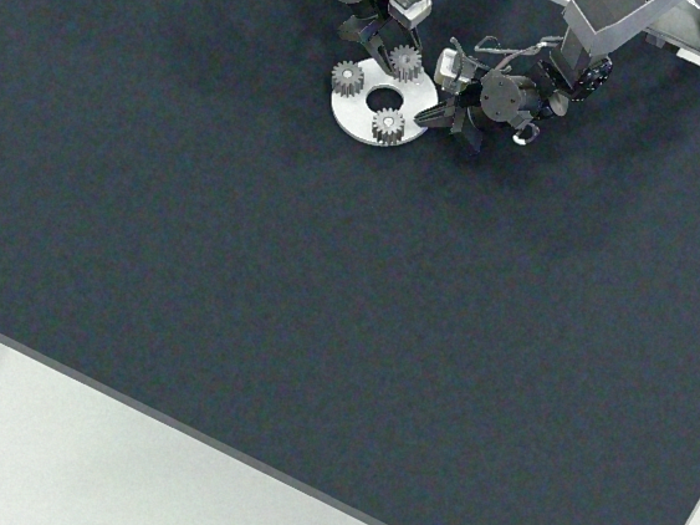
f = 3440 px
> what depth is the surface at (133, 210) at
4.37 m
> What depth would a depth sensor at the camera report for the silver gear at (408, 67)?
4.41 m
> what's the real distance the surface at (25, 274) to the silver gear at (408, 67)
0.56 m
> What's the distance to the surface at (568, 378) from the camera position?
4.23 m
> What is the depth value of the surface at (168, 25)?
4.53 m
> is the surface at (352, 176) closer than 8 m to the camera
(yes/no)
yes
